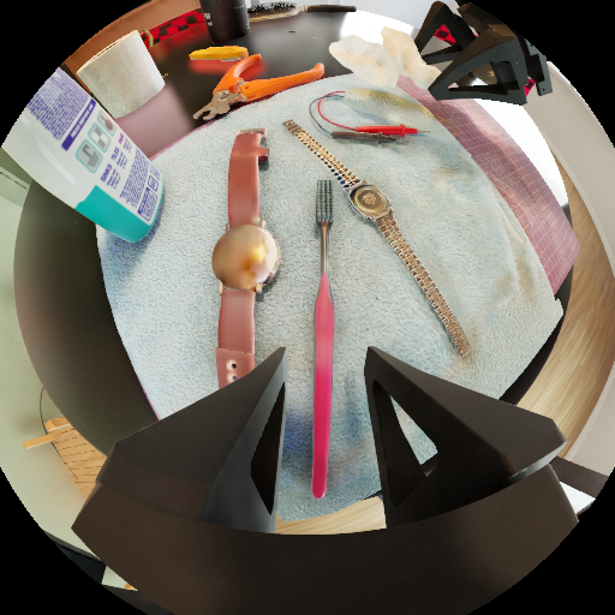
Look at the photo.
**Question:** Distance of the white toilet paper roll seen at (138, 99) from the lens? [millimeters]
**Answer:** approx. 160 mm

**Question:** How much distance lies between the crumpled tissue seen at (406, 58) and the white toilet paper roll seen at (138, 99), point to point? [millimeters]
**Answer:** approx. 302 mm

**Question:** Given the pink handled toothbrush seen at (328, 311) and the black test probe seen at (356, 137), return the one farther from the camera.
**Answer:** the black test probe

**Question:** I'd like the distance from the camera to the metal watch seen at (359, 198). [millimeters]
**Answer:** approx. 134 mm

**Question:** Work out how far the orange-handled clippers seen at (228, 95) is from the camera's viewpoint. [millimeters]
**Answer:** approx. 151 mm

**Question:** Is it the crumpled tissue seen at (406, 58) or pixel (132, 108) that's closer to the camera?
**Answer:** the crumpled tissue seen at (406, 58)

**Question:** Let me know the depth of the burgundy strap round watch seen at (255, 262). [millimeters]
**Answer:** approx. 123 mm

